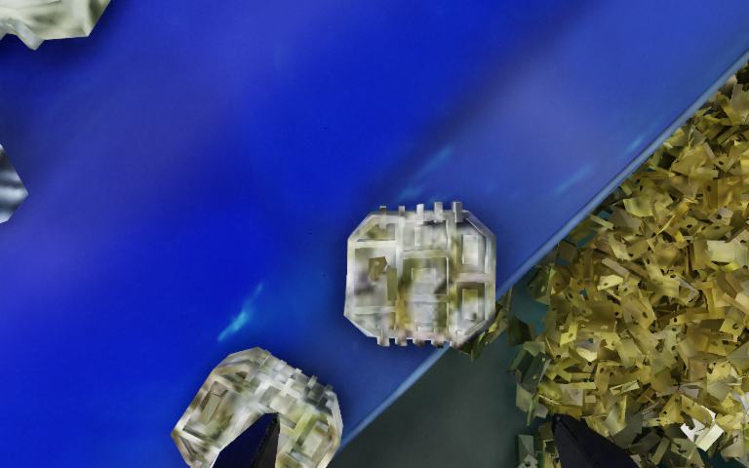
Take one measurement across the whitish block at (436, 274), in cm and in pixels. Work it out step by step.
Real size ≈ 4.5 cm
Endpoints: (347, 269), (495, 278)
Size in the image = √((495 - 347)² + (278 - 269)²) = 148 px
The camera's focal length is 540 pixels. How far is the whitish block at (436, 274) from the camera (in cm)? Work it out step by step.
Distance from the camera = focal length · real size / size in the image = 540 · 4.5 / 148 = 16.4 cm
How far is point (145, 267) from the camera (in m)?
0.179
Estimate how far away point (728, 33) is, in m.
0.179
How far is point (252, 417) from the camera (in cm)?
17.1
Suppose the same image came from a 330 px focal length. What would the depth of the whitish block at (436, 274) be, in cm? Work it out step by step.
Distance from the camera = focal length · real size / size in the image = 330 · 4.5 / 148 = 10.0 cm
